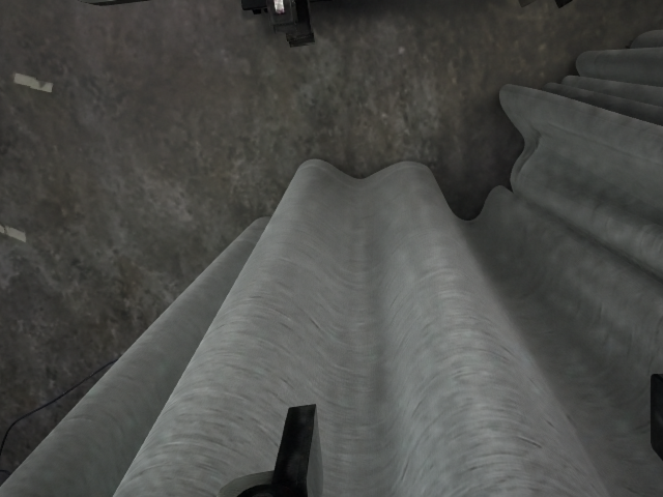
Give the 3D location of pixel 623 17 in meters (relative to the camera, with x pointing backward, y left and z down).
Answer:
(-1.338, -0.661, -0.525)

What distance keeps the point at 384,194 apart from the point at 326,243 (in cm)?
33.3

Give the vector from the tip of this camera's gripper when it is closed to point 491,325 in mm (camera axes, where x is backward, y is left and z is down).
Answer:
(-340, -98, 22)

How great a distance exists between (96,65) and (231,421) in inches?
50.98

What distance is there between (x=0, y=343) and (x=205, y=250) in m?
0.657

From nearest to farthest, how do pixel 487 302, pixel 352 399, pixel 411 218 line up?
pixel 352 399
pixel 487 302
pixel 411 218

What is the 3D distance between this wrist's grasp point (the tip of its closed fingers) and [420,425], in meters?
0.249

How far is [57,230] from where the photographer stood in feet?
5.185

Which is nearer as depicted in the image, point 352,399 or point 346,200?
point 352,399

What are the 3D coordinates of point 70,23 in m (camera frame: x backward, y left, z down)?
(-1.438, 0.620, -0.537)

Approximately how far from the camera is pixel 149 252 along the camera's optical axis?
1.577m

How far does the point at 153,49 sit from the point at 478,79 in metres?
0.775

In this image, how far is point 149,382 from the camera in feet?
2.170

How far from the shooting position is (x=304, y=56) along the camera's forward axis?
1416mm

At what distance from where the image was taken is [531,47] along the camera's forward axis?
137.0cm

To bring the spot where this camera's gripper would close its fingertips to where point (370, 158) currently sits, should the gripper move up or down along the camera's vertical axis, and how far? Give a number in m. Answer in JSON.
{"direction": "up", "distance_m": 0.264}

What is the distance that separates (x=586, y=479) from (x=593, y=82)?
39.90 inches

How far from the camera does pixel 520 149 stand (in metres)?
1.433

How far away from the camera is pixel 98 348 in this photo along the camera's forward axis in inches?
65.47

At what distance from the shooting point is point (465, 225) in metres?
1.373

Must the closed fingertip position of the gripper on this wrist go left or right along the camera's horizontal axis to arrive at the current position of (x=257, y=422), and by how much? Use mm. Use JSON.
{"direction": "left", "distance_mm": 91}

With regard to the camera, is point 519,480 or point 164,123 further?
point 164,123

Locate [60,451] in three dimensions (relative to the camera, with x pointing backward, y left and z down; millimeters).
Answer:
(-510, 229, 172)

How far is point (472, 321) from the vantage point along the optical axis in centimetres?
49.4

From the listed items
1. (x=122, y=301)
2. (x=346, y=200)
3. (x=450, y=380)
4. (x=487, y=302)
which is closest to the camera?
(x=450, y=380)

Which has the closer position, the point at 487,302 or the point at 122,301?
the point at 487,302

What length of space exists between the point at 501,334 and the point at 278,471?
41.4cm
